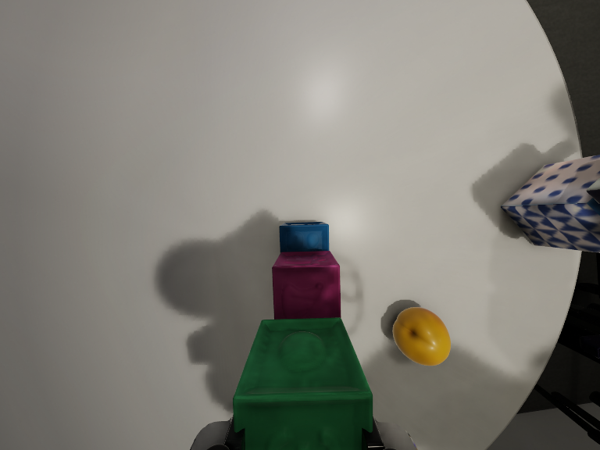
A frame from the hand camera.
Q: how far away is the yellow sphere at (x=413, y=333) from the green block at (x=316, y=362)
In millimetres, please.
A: 184
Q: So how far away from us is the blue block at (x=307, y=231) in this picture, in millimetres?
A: 197
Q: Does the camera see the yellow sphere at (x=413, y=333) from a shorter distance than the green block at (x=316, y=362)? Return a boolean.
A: False
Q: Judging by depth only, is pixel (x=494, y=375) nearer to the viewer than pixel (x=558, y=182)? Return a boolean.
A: False
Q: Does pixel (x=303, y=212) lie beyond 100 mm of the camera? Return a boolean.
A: True
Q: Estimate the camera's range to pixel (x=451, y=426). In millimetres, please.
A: 264
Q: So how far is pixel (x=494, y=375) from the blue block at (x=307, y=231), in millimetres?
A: 344
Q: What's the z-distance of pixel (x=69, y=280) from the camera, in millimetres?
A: 259
